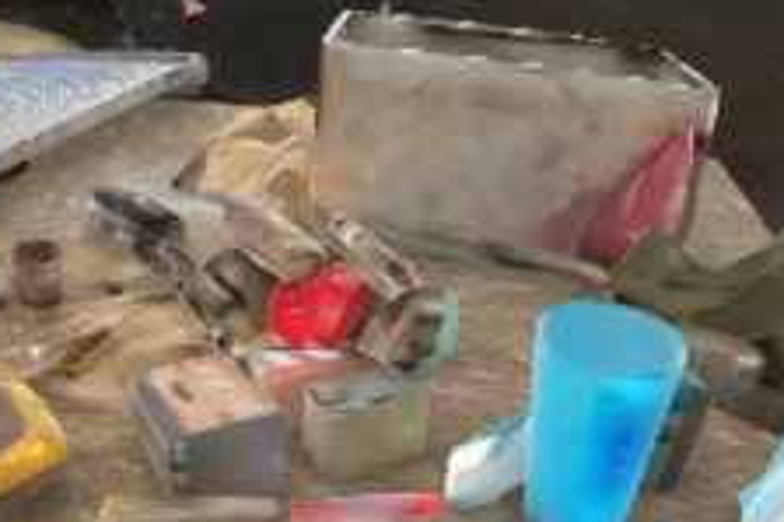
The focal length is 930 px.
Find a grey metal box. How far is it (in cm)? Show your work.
Position in the image: (477, 106)
Edges: (315, 126), (702, 170)
Span in pixels = sqrt((702 - 315)^2 + (170 - 126)^2) = 389 px
Actual span: about 28.6 cm
Distance = focal length * actual span / span in pixels = 930 * 28.6 / 389 = 68.4 cm
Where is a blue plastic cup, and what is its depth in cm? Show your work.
Position in the image: (603, 453)
Edges: (532, 420), (660, 430)
Span in pixels = sqrt((660 - 532)^2 + (430 - 420)^2) = 128 px
Actual span: about 5.7 cm
Distance = focal length * actual span / span in pixels = 930 * 5.7 / 128 = 41.4 cm
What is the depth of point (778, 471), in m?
0.396
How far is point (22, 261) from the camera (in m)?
0.564
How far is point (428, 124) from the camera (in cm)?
65.7
